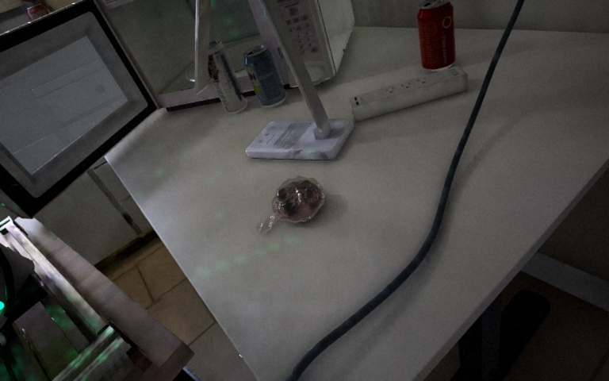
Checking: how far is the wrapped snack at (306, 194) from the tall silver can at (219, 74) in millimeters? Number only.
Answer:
458
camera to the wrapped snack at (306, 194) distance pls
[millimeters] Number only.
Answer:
481
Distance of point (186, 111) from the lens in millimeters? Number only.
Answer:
977
